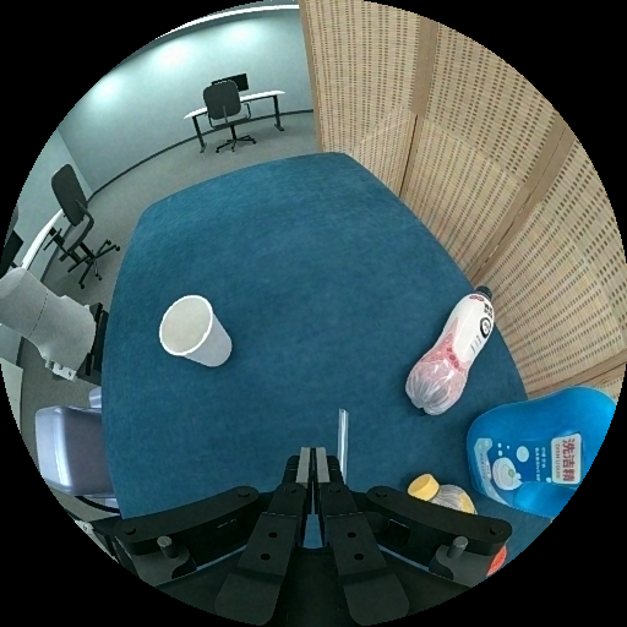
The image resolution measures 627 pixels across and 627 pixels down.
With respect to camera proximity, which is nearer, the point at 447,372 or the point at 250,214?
the point at 447,372

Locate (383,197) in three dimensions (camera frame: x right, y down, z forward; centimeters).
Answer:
(16.3, -26.9, 44.0)

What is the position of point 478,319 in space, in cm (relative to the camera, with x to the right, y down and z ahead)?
(20.6, 0.7, 22.0)

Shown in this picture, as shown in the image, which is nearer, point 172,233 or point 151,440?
point 151,440

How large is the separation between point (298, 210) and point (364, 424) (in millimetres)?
407

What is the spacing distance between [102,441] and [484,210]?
49.46 inches

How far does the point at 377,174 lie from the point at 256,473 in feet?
3.675

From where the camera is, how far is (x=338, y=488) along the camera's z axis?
67 mm

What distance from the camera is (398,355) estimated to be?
0.890 feet

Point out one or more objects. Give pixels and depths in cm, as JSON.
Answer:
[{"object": "clear straw", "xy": [343, 436], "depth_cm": 21.9}, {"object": "white paper cup", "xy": [192, 325], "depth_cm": 26.6}]

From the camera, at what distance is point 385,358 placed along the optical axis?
0.271 metres

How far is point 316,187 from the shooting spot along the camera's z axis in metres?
0.464

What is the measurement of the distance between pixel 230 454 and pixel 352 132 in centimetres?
116.6

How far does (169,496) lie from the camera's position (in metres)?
0.180

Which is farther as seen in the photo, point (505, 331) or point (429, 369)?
point (505, 331)

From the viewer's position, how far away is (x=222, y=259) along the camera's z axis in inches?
14.37

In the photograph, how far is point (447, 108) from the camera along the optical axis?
380 millimetres

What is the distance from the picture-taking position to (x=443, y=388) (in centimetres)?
19.0
